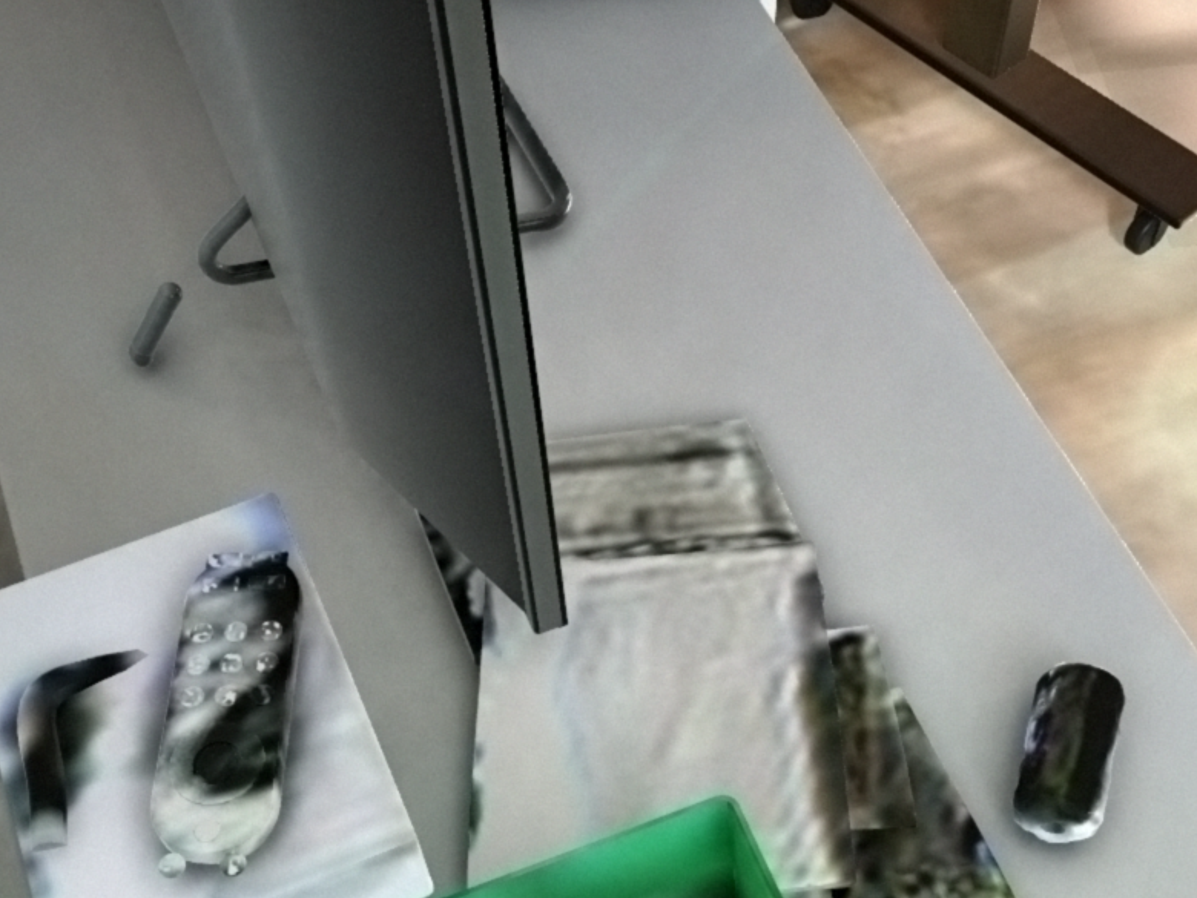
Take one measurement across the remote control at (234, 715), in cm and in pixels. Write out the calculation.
Actual size ≈ 3.9 cm
Opposite edges: (167, 707), (289, 722)
Size in pixels = √((289 − 167)² + (722 − 707)²) = 123 px
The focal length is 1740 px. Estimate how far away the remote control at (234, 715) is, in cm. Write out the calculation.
Distance from the camera = focal length × actual size ÷ size in pixels = 1740 × 3.9 ÷ 123 = 55.2 cm
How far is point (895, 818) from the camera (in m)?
0.688
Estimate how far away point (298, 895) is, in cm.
52.4
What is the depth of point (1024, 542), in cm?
77.0
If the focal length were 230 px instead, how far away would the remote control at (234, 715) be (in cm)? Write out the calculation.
Distance from the camera = focal length × actual size ÷ size in pixels = 230 × 3.9 ÷ 123 = 7.3 cm
